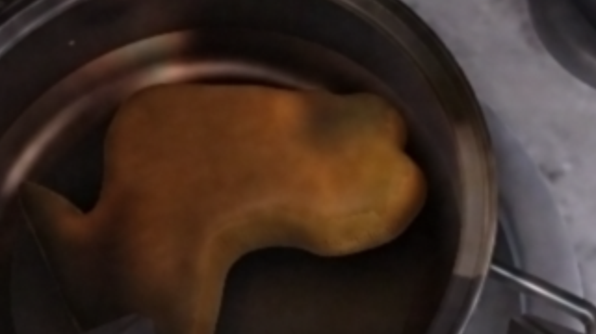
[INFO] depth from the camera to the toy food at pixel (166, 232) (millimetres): 190
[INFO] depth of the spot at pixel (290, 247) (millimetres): 206
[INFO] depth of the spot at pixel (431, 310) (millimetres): 198
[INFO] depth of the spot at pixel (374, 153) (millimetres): 189
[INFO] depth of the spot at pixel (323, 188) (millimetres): 188
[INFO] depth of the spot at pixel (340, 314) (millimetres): 199
